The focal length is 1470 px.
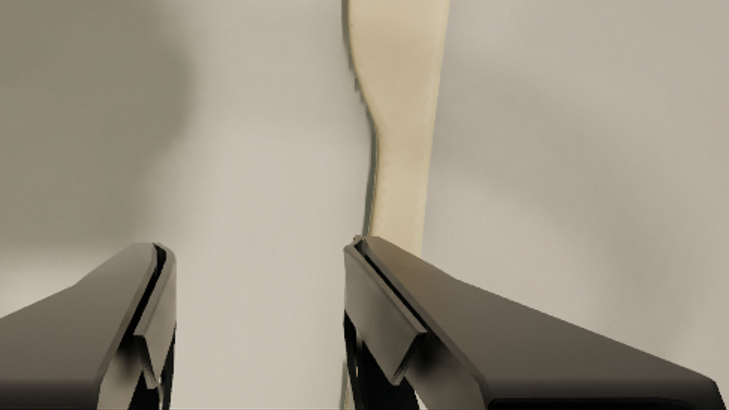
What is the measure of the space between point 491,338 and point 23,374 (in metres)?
0.045

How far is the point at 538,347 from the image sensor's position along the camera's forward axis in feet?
0.455

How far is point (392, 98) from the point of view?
25.4cm

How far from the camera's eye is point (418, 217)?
26.5 cm

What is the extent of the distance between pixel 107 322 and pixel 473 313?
38 millimetres

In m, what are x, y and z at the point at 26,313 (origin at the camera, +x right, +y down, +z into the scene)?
(-0.035, 0.011, 0.149)

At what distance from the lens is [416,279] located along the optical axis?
0.553ft

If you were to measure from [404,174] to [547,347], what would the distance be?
123 millimetres

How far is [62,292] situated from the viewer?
0.524 ft

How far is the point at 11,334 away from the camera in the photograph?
14.0 cm

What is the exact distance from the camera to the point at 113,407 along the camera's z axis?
135 mm

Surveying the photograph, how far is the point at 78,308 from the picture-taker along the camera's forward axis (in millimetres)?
152

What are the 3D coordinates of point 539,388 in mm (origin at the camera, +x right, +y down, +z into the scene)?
(15, 16, 128)
